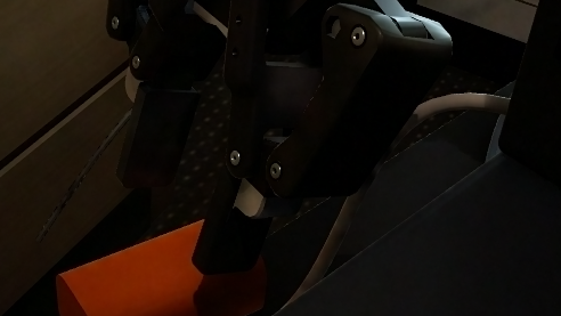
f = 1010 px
Please report the distance between the lens and point (157, 124). Measure in centimeters. Tell me briefly.

Somewhere near 34.5 centimeters.

Is point (121, 63) at a shallower depth than point (441, 284)? (Y/N)

N

Let me check the distance from point (559, 241) to point (121, 63). Measure in centimeters. Tell me briefly.

It's about 99.1 centimeters.

Distance of point (559, 241) from the lens (centimeters)? Tell me briefly.

Close to 22.0 centimeters.

If you measured straight from point (454, 300) to point (463, 269) with a ruler, what would you get (centimeters)? Tell me briefly.

It comes to 0.9 centimeters.

How much distance separates the camera from point (463, 269) (centimeters)? Tell me briefly.

The depth is 21.1 centimeters.

